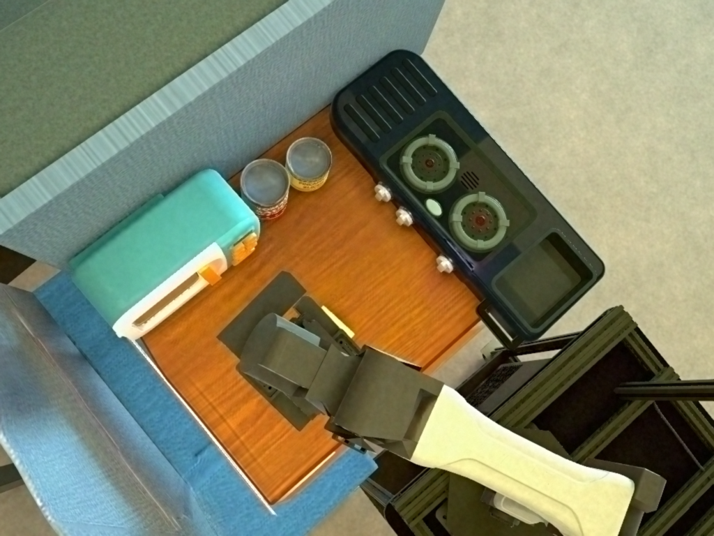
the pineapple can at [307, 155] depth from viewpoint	99 cm
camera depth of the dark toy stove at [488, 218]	102 cm
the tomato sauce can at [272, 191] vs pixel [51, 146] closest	Pixel [51, 146]
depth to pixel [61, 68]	71 cm
